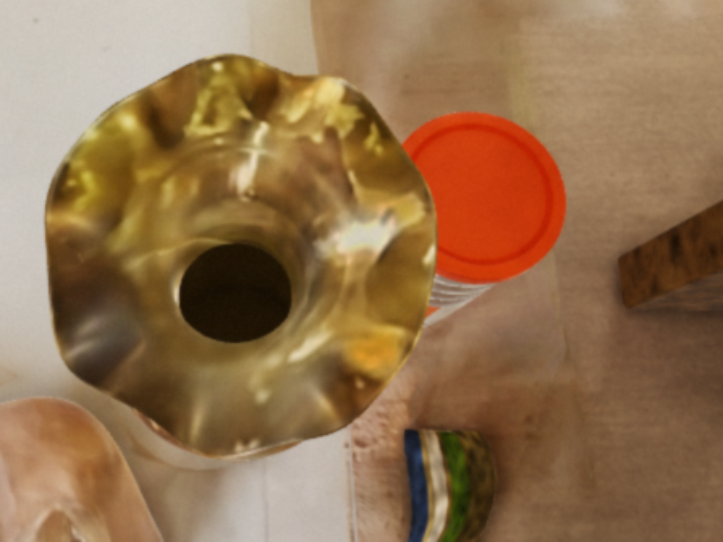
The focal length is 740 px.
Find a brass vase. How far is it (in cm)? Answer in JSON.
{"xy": [181, 287], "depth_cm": 39.8}
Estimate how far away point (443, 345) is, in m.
0.53
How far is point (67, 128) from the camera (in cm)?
56.9
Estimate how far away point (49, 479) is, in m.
0.41
